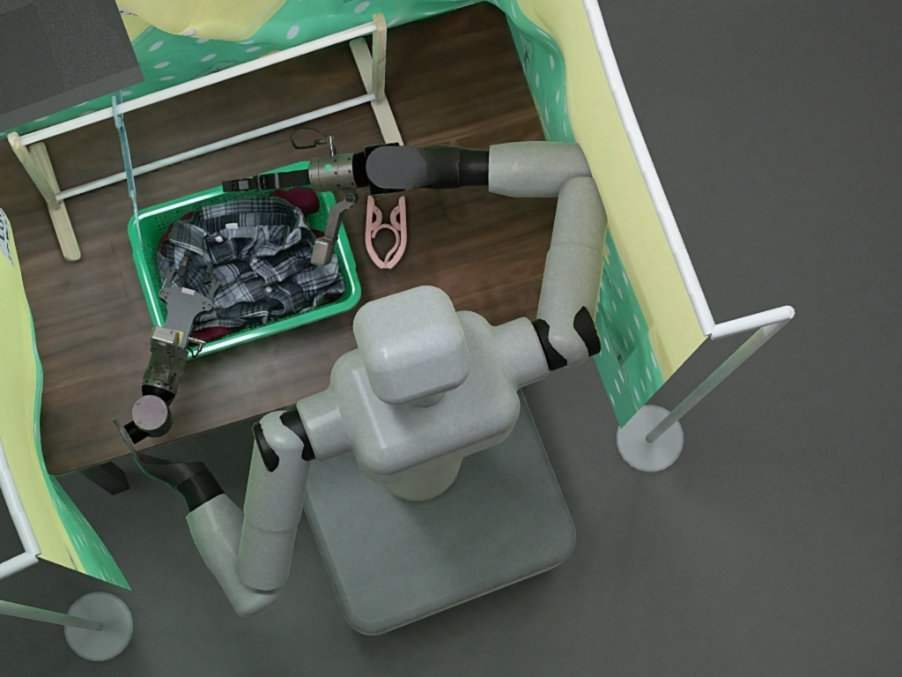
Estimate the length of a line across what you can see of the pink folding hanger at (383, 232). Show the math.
Physical size ≈ 7.2 cm
Endpoints: (365, 232), (406, 232)
Size in the image = 406 - 365 = 41 px
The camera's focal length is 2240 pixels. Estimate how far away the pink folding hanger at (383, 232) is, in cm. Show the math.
Distance from the camera = focal length × physical size / size in the image = 2240 × 7.2 / 41 = 393.4 cm
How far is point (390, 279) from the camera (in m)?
3.92
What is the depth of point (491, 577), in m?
4.32
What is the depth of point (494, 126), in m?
3.97
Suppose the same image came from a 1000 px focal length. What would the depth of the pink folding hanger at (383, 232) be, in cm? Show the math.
Distance from the camera = focal length × physical size / size in the image = 1000 × 7.2 / 41 = 175.6 cm
